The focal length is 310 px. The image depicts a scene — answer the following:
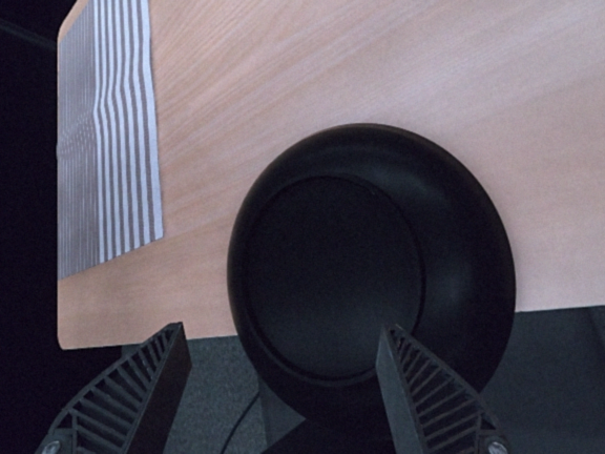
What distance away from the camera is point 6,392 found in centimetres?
92.5

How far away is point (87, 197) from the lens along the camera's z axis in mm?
462

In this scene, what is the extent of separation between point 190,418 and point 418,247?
1296mm

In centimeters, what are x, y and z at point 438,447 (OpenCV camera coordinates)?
(3.6, 5.9, 8.5)

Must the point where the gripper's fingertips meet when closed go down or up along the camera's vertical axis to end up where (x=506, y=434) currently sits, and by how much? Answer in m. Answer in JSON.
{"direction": "down", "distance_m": 0.225}

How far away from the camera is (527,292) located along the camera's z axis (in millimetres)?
159

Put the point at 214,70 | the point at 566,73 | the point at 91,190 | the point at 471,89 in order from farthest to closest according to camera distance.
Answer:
the point at 91,190
the point at 214,70
the point at 471,89
the point at 566,73

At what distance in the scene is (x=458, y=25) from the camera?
18.7 cm

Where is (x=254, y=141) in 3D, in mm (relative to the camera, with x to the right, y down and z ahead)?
(-43, -76, 276)

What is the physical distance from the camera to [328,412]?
19.5cm

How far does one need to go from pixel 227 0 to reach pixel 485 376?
1.246 feet

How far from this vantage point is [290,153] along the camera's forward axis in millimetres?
230

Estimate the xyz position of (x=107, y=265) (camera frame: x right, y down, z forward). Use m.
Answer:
(-0.261, 0.051, 0.415)

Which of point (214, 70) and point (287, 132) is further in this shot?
point (214, 70)

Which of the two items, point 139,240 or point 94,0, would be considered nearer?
point 139,240

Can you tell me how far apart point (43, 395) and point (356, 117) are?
1.31 m

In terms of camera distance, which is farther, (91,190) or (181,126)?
(91,190)

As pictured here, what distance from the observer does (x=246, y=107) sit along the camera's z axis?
0.938 feet

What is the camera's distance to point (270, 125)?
0.27m

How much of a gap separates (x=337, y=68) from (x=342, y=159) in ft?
0.27

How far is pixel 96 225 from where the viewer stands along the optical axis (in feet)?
1.44

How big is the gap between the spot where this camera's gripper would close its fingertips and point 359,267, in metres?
0.06

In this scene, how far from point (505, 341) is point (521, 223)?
0.06m

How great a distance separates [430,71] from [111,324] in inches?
17.26

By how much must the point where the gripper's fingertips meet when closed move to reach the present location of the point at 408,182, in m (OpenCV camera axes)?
(0.061, -0.067, 0.036)

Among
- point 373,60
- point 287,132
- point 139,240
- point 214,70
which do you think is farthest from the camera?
point 139,240

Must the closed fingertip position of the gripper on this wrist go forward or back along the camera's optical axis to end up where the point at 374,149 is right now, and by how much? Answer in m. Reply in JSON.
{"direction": "forward", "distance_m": 0.052}
